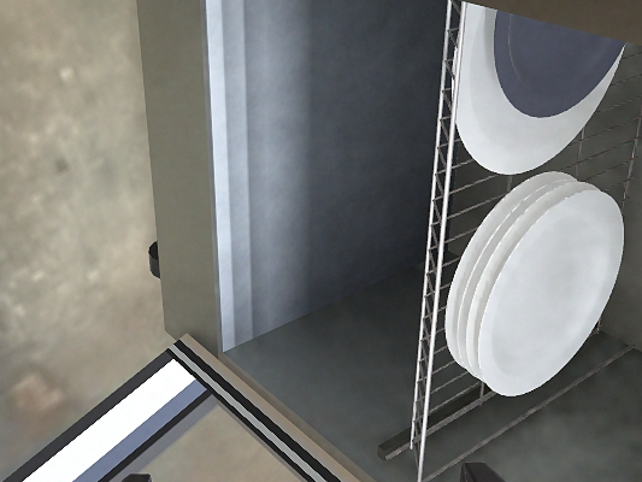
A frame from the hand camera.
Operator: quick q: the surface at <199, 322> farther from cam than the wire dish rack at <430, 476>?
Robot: yes
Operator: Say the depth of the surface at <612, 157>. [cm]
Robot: 104.0
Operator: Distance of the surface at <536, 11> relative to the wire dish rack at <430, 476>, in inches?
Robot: 20.1
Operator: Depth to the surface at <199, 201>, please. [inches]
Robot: 39.0
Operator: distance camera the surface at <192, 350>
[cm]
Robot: 110.4
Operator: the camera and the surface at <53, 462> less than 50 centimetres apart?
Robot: no
